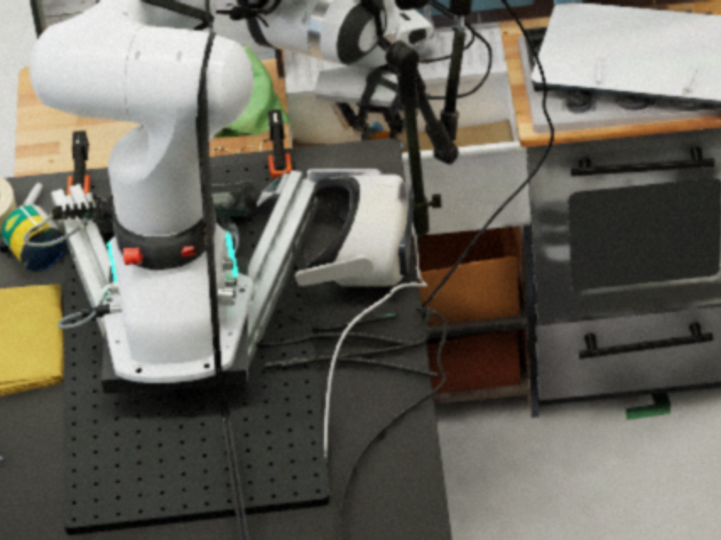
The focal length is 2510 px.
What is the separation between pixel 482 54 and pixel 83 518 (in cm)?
115.5

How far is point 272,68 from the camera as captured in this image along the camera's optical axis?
3.72 meters

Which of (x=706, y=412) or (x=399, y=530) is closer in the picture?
(x=399, y=530)

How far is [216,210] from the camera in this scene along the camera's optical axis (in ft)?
10.44

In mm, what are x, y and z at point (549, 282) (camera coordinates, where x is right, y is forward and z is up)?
(283, 3757, -19)

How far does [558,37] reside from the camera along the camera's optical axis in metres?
3.65

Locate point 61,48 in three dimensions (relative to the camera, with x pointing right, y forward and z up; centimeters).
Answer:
(-33.2, 279.0, 24.7)

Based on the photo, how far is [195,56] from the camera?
2.76 m

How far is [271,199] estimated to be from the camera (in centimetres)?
320.3

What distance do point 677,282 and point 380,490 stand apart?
1.04 meters

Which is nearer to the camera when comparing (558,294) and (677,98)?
(677,98)

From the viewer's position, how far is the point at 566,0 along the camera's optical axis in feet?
12.15

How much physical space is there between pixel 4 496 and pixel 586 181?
3.626ft

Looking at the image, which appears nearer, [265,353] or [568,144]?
[265,353]

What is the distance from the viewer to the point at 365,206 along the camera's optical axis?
308.7 cm

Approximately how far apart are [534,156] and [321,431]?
2.643 feet

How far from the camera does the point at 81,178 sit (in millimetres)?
3288
